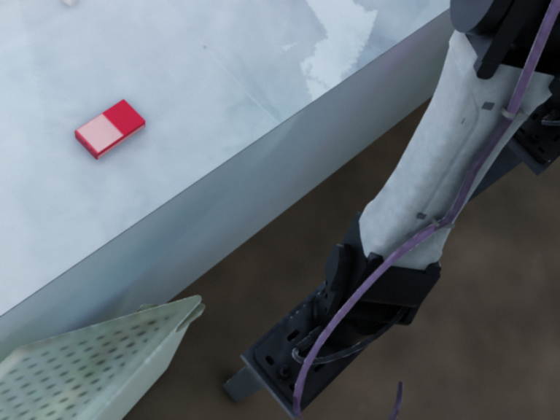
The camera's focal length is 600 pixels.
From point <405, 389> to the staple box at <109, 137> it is 88.8cm.
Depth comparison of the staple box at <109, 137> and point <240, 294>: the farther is point <240, 294>.
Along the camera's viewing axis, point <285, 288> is 127.9cm out.
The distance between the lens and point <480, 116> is 38.5cm.
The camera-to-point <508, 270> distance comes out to 143.7cm.
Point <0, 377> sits 60.8cm from the camera.
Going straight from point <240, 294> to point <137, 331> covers 59.7cm.
